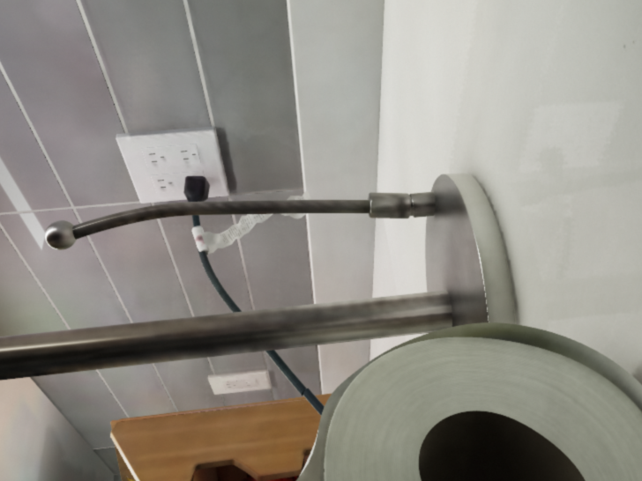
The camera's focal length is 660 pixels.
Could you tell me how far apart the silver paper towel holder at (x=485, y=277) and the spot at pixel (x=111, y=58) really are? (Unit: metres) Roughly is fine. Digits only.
0.55
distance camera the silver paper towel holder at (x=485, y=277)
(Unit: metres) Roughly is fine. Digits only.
0.33
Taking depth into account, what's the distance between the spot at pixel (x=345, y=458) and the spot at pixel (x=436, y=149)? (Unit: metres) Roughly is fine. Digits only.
0.33
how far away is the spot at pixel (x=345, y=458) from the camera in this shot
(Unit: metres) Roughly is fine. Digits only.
0.18
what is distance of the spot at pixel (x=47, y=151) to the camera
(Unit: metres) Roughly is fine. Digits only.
0.83
